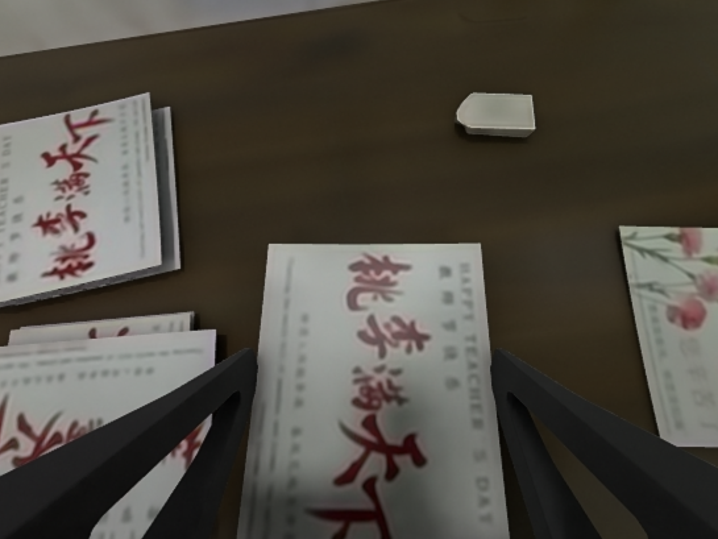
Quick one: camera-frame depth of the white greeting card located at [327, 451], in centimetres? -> Approximately 10.0 cm.
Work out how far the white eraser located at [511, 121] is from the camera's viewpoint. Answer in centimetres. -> Depth: 16.3 cm.
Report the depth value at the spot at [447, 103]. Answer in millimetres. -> It's about 182 mm away.
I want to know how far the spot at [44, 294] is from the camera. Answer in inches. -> 6.3 in.
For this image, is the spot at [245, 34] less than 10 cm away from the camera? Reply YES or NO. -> NO
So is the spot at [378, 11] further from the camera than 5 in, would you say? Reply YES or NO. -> YES
